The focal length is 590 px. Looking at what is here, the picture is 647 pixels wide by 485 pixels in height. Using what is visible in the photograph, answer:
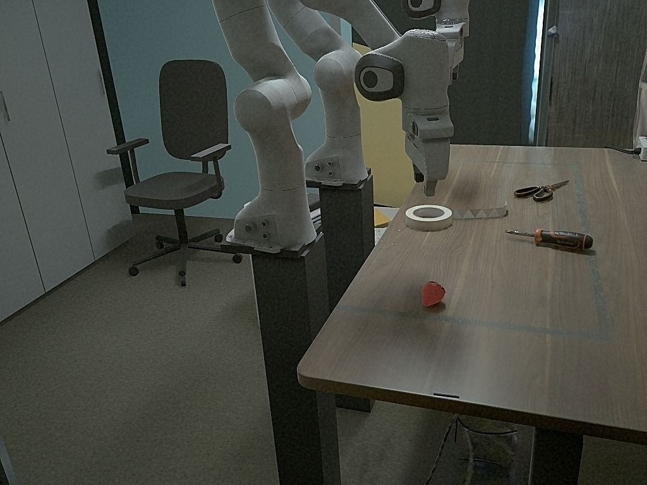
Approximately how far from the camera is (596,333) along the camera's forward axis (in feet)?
3.338

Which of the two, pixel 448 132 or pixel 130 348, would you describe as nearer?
pixel 448 132

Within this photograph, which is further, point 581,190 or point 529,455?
point 529,455

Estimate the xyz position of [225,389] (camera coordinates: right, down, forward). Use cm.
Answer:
(-39.0, 58.6, 234.9)

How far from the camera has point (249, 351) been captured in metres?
2.588

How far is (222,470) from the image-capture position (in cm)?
195.6

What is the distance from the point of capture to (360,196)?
1.832 metres

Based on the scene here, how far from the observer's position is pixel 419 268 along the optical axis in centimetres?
128.8

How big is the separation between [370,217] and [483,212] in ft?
1.629

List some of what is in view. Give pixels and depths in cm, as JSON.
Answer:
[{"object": "white tape", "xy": [445, 215], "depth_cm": 149.7}, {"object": "red toy fruit", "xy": [436, 291], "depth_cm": 112.4}]

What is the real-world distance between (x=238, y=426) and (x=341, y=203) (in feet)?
3.010

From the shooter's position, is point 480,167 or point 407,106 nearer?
point 407,106

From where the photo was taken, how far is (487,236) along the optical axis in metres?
1.423

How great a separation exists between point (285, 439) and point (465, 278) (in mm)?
750

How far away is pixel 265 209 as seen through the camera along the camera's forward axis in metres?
1.390

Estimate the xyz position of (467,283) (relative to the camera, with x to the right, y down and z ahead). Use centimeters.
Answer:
(29.5, 8.4, 121.4)

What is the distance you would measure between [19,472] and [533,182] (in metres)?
1.929

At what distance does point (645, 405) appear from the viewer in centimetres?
84.6
